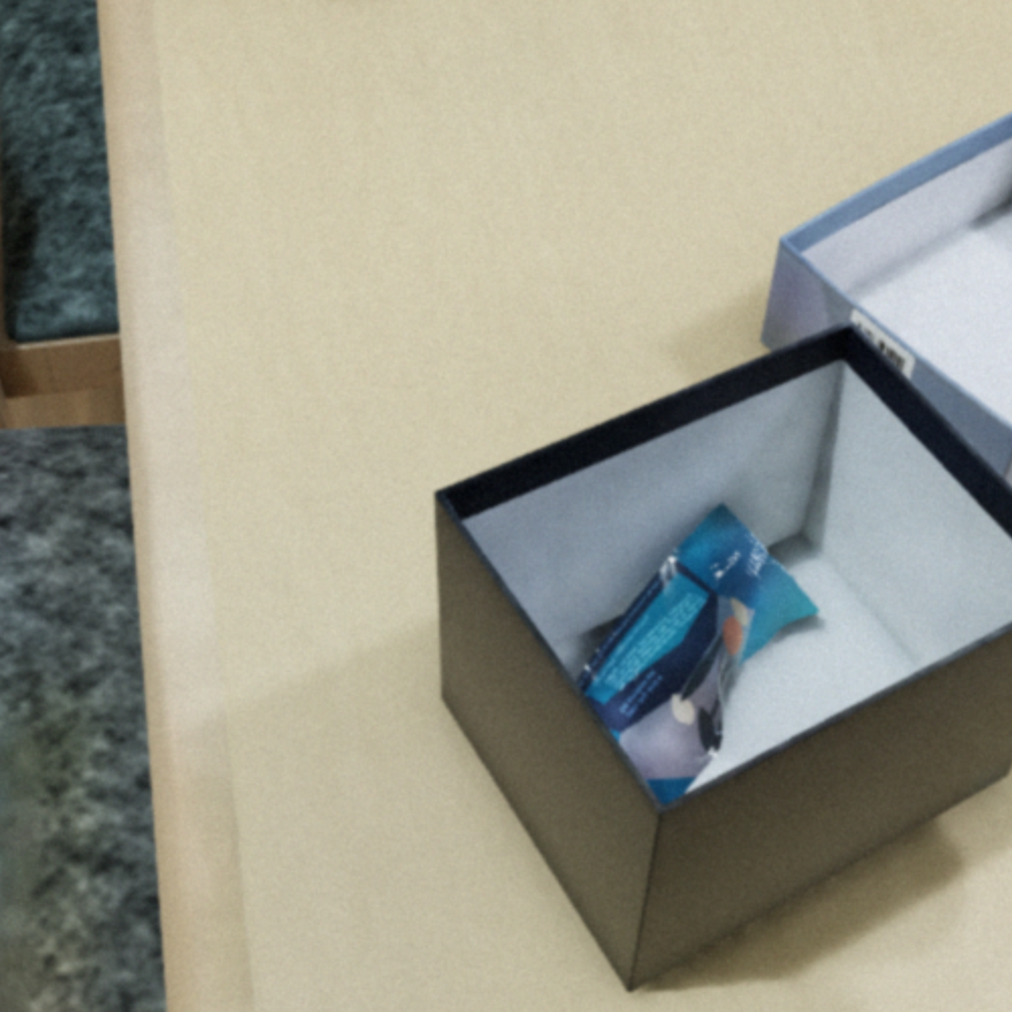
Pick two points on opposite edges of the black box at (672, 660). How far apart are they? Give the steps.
Actual size ≈ 18.2 cm
Opposite edges: (487, 768), (999, 473)
Size in the image = √((999 - 487)² + (768 - 473)²) = 591 px
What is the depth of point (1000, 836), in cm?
54.5
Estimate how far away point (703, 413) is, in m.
0.521
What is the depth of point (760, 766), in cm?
42.8
